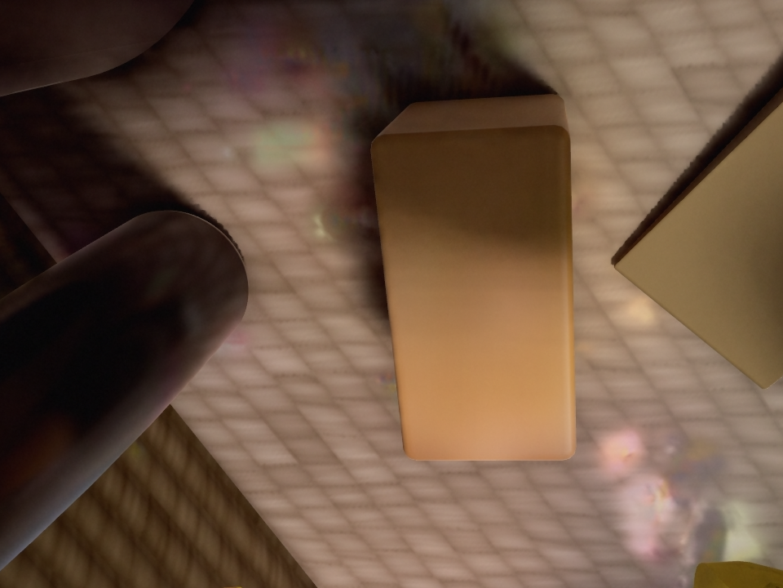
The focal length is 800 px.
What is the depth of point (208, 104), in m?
0.181
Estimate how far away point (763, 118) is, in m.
0.163
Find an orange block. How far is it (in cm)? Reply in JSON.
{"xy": [496, 386], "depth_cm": 15.4}
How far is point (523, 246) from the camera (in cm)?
14.3
